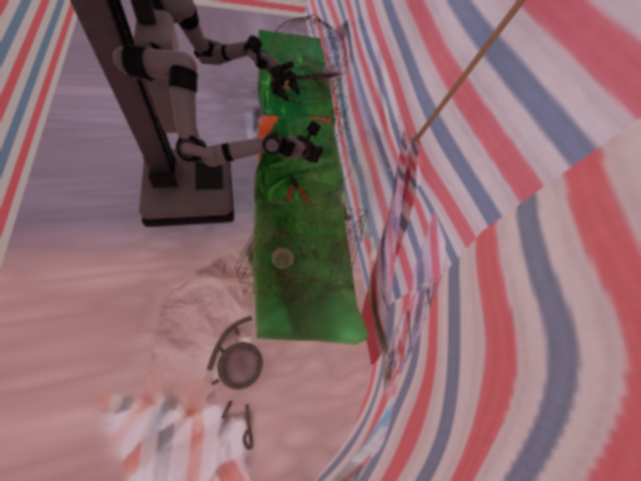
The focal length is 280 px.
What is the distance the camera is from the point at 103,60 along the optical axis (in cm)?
99.0

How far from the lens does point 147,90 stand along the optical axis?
110.1 centimetres

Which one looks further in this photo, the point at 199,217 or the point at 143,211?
the point at 199,217

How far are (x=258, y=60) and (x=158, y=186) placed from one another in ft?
2.77

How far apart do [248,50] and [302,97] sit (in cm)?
78.3

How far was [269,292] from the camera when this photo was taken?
1155mm

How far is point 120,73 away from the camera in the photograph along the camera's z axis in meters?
1.04

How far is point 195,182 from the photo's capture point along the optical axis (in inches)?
63.53

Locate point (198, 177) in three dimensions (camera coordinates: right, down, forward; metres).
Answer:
(-0.705, -0.365, 1.632)

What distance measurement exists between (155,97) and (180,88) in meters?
0.27

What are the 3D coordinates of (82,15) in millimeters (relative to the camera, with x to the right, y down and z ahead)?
(-736, -693, 871)

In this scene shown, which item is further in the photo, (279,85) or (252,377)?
(252,377)

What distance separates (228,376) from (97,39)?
1.39 meters

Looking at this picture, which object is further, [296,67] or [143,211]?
[296,67]

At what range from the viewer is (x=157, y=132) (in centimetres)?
129.1

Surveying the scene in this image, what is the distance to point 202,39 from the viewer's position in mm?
1241

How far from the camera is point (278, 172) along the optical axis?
1526 mm
